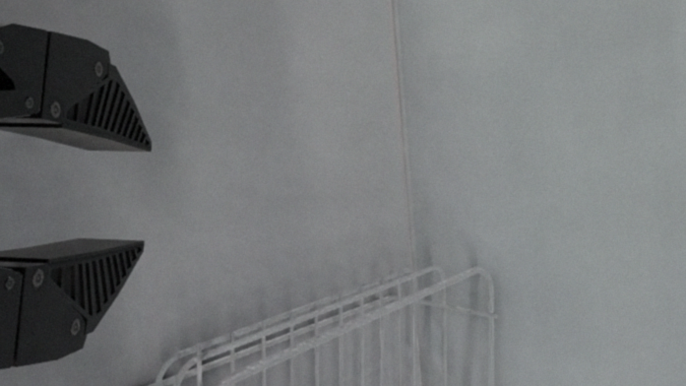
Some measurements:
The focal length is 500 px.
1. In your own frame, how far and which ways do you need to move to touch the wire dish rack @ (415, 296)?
Right: 15 centimeters, then down: 7 centimeters, then forward: 19 centimeters.
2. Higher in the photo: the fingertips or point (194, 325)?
The fingertips.
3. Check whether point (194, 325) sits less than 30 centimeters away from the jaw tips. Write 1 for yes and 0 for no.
1
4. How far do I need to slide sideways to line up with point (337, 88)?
Right: 9 centimeters.
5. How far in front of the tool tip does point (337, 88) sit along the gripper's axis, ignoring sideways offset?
24 centimeters.
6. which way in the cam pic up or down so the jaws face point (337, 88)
Up.
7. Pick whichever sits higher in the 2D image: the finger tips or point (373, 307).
The finger tips.
